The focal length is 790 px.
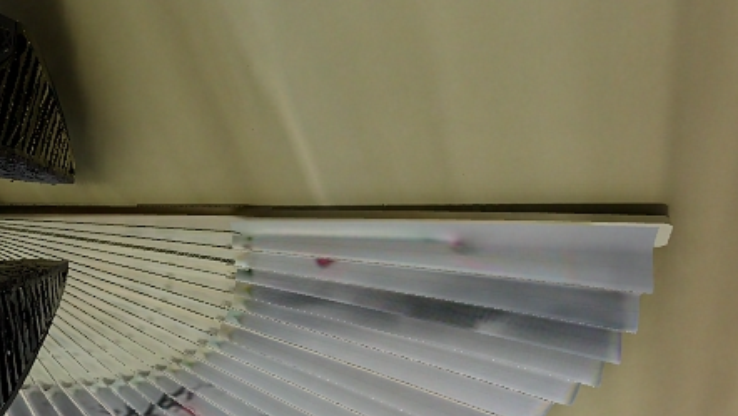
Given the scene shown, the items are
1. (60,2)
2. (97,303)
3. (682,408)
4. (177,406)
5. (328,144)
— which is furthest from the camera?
(177,406)

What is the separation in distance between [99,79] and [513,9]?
9.7cm

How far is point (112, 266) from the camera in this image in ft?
0.754

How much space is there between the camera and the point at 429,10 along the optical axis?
0.537 ft

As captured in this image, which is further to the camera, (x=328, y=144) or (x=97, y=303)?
(x=97, y=303)

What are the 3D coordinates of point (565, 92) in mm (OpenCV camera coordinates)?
(43, -25, 177)

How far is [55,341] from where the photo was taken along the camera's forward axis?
0.258 meters

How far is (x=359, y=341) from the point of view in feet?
0.794

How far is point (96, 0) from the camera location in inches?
6.62

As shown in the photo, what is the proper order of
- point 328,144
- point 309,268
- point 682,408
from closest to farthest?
point 328,144, point 309,268, point 682,408

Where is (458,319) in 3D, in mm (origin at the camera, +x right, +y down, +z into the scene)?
(25, 31, 226)

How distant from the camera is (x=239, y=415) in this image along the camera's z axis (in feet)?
0.947

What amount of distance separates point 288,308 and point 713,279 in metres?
0.118

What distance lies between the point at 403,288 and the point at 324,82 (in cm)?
6.7

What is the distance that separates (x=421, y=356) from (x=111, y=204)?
0.103 meters

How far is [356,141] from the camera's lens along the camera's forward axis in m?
0.193

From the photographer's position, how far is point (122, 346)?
261 millimetres

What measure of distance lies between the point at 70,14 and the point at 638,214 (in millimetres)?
144

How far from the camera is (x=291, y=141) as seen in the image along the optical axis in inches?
7.67

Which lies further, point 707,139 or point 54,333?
point 54,333

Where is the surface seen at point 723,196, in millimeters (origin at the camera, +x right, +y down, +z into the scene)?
(85, -3, 196)

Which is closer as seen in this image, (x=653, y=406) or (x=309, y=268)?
(x=309, y=268)

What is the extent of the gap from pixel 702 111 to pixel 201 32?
111mm
